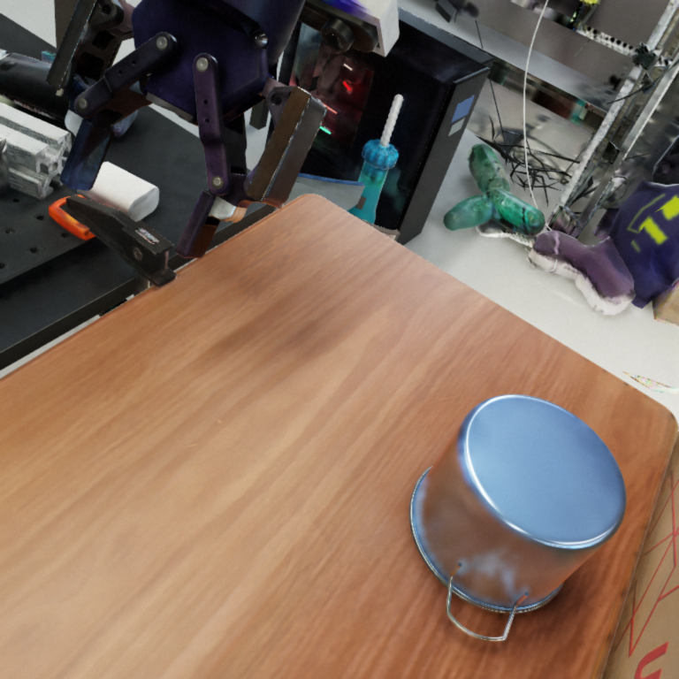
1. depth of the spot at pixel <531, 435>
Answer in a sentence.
From the lens, the spot at pixel <531, 435> is about 337 millimeters away.
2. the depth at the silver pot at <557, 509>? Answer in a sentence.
The silver pot at <557, 509> sits 309 millimeters from the camera.
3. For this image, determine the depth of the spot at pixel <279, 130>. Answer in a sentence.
From where the picture was taken, the spot at pixel <279, 130> is about 324 millimeters away.
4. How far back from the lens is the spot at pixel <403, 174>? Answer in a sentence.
The depth of the spot at pixel <403, 174> is 1721 millimeters.
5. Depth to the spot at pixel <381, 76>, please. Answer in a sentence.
The depth of the spot at pixel <381, 76> is 1625 millimeters.
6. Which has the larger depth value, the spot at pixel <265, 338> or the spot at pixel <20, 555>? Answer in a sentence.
Between the spot at pixel <265, 338> and the spot at pixel <20, 555>, the greater distance from the camera belongs to the spot at pixel <265, 338>.
